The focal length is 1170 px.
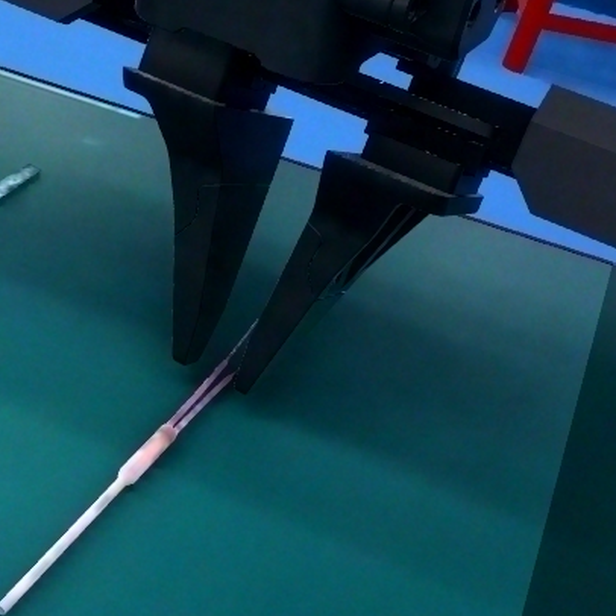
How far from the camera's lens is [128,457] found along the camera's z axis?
0.946ft

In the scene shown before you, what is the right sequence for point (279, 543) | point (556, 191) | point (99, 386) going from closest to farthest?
point (556, 191)
point (279, 543)
point (99, 386)

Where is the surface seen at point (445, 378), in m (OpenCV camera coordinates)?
(0.039, 0.020, 0.338)

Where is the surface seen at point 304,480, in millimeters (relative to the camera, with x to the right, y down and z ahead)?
(-1, 43, 294)

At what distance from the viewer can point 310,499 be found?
0.947 ft

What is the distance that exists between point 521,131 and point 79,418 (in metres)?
0.13

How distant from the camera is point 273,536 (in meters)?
0.28

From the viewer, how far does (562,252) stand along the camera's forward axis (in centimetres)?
40.7

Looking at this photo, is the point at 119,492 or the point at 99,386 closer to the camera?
the point at 119,492

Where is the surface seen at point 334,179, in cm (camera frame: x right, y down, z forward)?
(0.6, -3.0, 27.2)

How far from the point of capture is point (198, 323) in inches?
12.06

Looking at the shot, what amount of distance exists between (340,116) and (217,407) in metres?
1.95

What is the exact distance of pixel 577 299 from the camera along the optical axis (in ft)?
1.26

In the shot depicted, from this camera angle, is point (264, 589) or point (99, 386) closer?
point (264, 589)

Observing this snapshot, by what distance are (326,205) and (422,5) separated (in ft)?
0.24

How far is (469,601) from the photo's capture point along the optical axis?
10.73 inches

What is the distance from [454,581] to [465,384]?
2.93 inches

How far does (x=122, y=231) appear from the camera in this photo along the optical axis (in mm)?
369

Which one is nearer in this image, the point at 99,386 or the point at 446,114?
the point at 446,114

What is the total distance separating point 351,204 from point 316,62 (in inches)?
2.38

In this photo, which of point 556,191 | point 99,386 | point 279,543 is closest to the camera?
point 556,191

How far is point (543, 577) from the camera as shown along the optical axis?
0.28 meters

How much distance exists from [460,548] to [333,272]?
7.2cm
